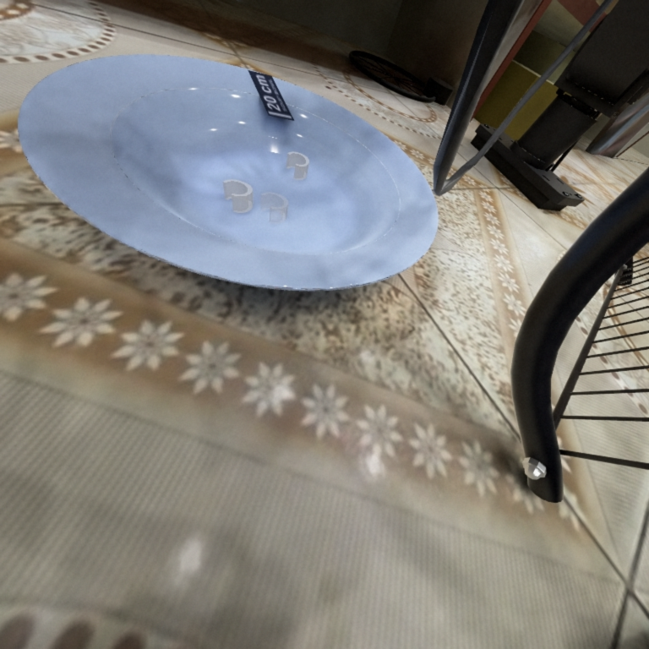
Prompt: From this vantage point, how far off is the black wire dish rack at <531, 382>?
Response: 7.7 centimeters

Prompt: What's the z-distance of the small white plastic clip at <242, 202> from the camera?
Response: 11.7 centimeters

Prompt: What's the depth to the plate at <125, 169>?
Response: 8.3 centimeters

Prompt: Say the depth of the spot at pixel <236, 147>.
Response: 14.7 centimeters

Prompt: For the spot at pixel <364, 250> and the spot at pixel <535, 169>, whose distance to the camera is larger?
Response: The spot at pixel <535, 169>

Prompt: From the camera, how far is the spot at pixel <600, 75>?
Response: 22.7 centimeters

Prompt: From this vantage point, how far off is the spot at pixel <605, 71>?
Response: 22.2 centimeters

